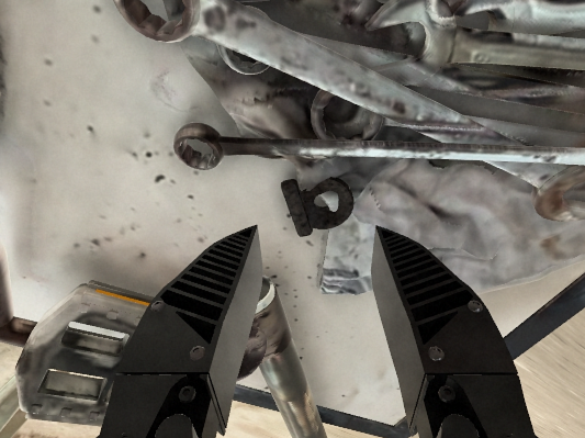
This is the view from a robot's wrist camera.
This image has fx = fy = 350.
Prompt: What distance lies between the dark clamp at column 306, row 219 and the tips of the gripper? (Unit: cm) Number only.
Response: 4.1

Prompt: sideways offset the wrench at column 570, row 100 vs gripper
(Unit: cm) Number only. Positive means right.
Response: 10.8

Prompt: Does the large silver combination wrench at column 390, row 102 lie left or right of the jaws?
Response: right

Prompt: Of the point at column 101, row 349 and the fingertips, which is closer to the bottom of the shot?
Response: the point at column 101, row 349

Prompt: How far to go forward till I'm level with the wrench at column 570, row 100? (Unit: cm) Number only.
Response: 4.0

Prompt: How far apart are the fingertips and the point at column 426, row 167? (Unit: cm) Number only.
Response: 7.1

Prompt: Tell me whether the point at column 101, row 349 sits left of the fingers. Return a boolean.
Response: true

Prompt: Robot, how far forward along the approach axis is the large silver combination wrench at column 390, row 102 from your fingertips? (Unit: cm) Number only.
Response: 3.0

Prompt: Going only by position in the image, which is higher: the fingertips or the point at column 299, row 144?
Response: the point at column 299, row 144

